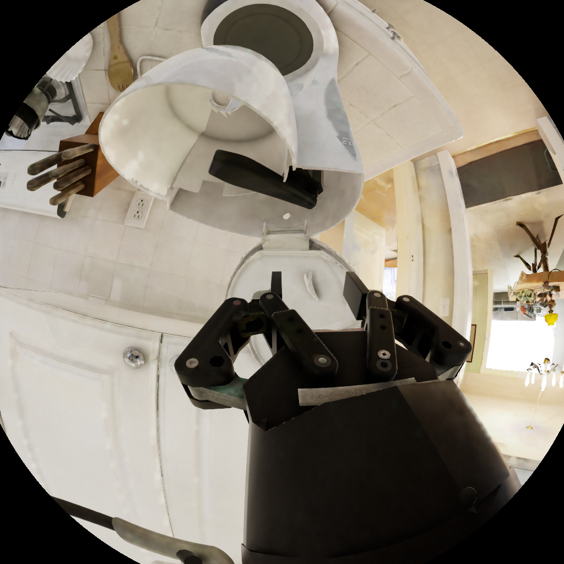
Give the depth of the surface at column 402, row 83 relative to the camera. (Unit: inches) 8.6in.
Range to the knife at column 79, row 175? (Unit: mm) 238mm.
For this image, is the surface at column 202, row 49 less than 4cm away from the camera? No.
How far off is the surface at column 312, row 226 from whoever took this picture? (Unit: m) 0.241m.
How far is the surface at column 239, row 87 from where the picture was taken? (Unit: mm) 72mm.
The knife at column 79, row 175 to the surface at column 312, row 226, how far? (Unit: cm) 42.7cm.
